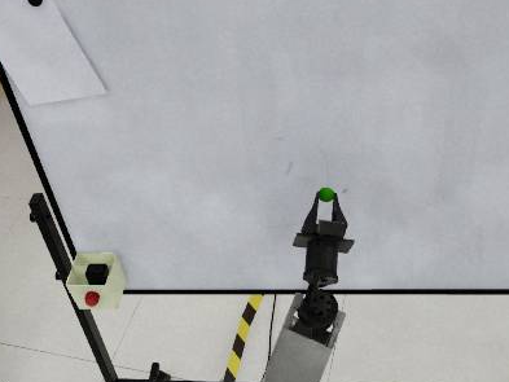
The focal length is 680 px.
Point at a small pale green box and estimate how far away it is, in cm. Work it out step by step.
Location: (78, 280)
Opposite edges: (95, 252), (95, 309)
Apparent size = 309 - 252 = 57 px
Physical size: about 13.2 cm
Distance from the camera = focal length * physical size / apparent size = 680 * 13.2 / 57 = 157.5 cm
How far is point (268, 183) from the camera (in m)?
1.42
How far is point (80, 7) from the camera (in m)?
1.22
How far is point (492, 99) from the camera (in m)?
1.22
